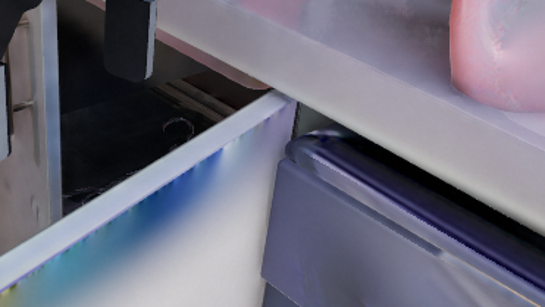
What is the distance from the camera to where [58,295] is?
0.37 metres

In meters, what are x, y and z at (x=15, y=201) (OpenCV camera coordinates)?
(-0.332, 0.062, 0.934)

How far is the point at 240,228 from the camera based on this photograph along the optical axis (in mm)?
544

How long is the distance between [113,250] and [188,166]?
7.3 cm

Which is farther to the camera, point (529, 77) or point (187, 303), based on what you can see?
point (187, 303)

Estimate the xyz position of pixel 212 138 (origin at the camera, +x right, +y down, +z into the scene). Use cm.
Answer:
(-3.9, -0.9, 48.0)

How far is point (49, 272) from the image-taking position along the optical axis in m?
0.36

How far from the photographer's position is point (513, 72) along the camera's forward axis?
17.35 inches

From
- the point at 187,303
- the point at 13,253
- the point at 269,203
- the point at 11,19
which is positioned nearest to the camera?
the point at 11,19

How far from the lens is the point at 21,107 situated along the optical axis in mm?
807

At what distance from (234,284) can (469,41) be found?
257 mm

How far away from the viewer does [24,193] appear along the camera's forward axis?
2.975 ft

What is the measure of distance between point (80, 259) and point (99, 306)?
1.80 inches

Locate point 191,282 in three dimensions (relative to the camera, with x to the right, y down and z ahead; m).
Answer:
(-0.056, 0.089, 0.506)

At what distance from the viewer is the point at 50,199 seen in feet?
2.83

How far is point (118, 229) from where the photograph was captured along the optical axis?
400 millimetres

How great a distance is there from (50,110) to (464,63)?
0.51 metres

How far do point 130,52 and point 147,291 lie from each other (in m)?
0.18

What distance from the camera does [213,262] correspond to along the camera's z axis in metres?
0.53

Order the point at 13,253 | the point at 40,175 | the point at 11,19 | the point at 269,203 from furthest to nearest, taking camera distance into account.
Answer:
the point at 40,175 > the point at 269,203 > the point at 13,253 > the point at 11,19

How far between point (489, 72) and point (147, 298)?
0.24 metres

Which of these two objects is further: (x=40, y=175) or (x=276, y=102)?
(x=40, y=175)

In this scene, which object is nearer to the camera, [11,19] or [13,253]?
[11,19]
